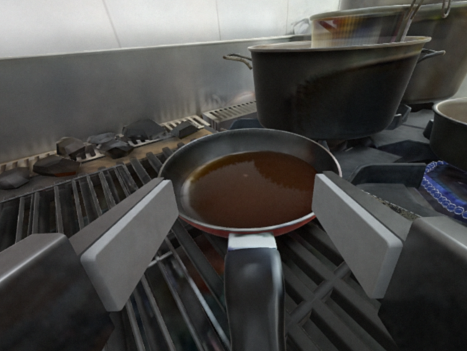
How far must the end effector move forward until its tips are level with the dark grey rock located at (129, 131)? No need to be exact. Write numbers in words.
thirty-four centimetres
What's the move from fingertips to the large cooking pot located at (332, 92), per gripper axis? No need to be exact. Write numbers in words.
twelve centimetres right, five centimetres up and twenty-three centimetres forward
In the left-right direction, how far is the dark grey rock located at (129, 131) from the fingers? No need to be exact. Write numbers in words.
twenty-three centimetres left
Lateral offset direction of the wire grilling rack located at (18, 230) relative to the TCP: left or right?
left
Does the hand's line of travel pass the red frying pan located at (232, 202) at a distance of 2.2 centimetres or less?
no
